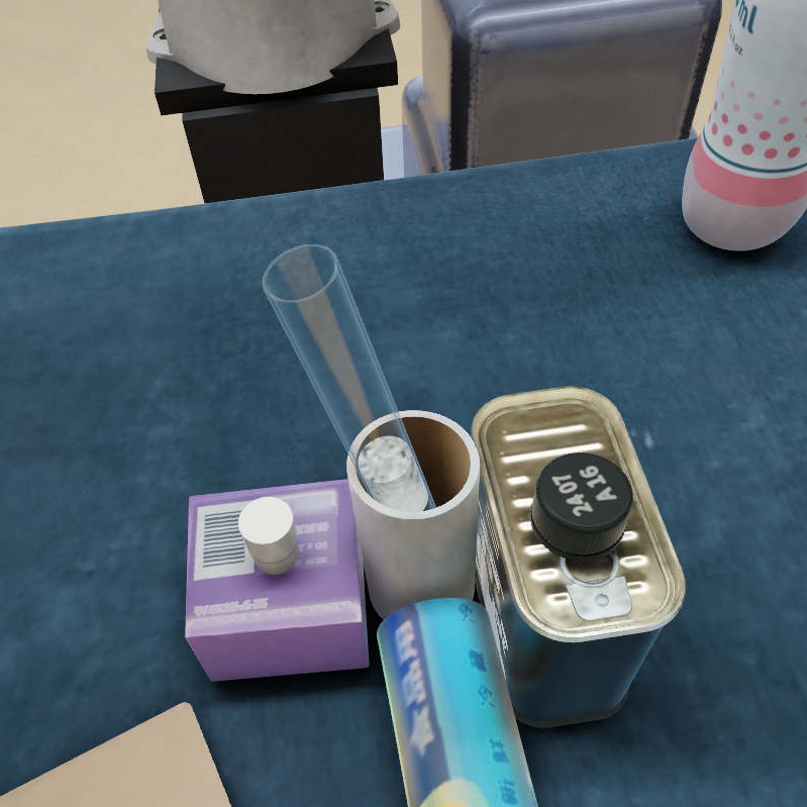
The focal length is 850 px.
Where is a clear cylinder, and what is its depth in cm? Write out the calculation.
Position in the image: (356, 413)
Opposite edges: (318, 396), (382, 370)
Size in pixels = sqrt((382 - 318)**2 + (396 - 370)**2) = 69 px
Actual size ~ 2.0 cm
Distance = focal length * actual size / size in pixels = 850 * 2.0 / 69 = 24.6 cm
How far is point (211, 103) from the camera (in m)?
0.601
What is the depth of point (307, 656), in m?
0.336
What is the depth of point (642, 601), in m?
0.267
